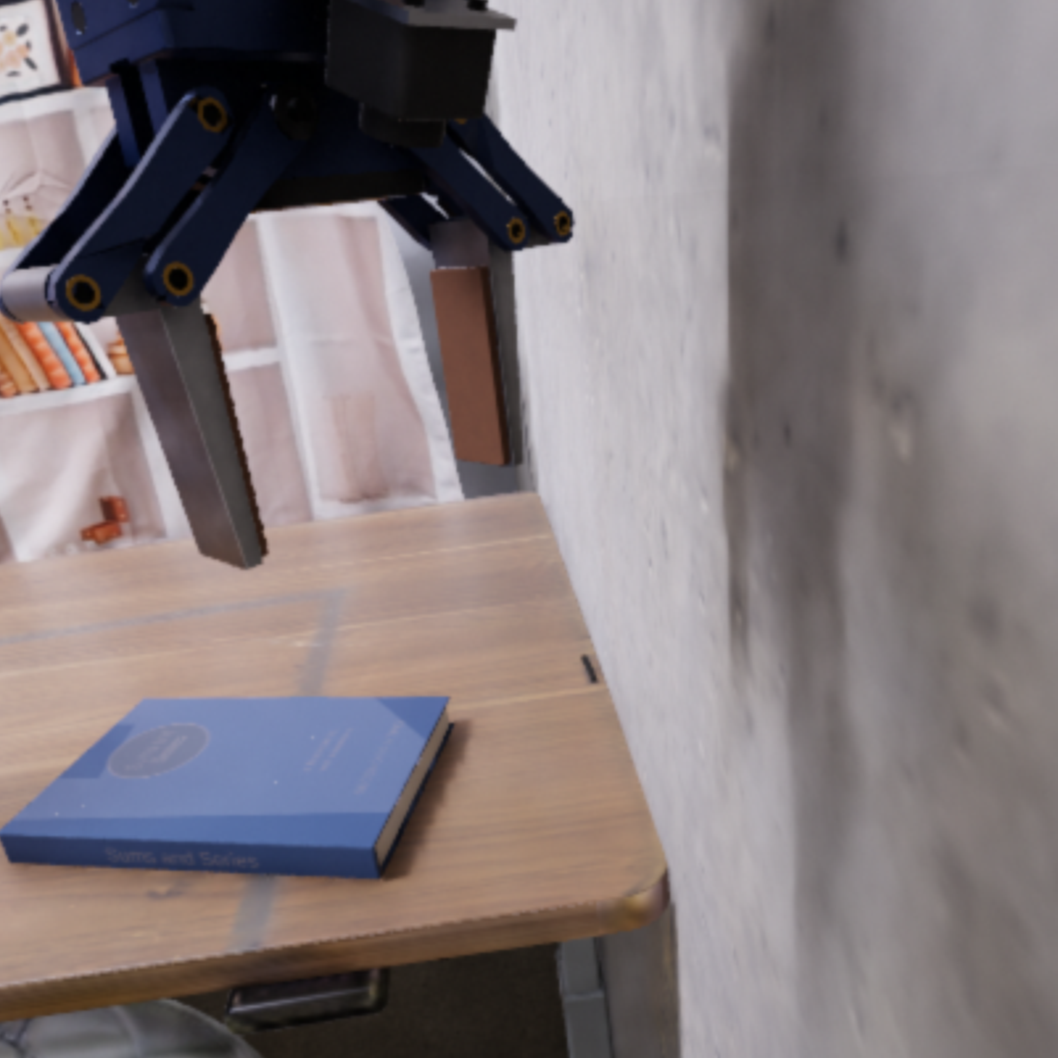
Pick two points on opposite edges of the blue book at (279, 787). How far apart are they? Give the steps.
True size ~ 25.0 cm
Edges: (44, 787), (424, 787)
Size in pixels = 424 - 44 = 380 px
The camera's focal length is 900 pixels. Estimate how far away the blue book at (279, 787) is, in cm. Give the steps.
Distance = focal length * true size / size in pixels = 900 * 25.0 / 380 = 59.2 cm
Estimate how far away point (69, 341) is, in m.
1.065
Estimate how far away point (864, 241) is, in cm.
16.9
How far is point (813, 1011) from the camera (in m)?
0.257
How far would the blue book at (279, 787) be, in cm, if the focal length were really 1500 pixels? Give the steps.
Distance = focal length * true size / size in pixels = 1500 * 25.0 / 380 = 98.7 cm
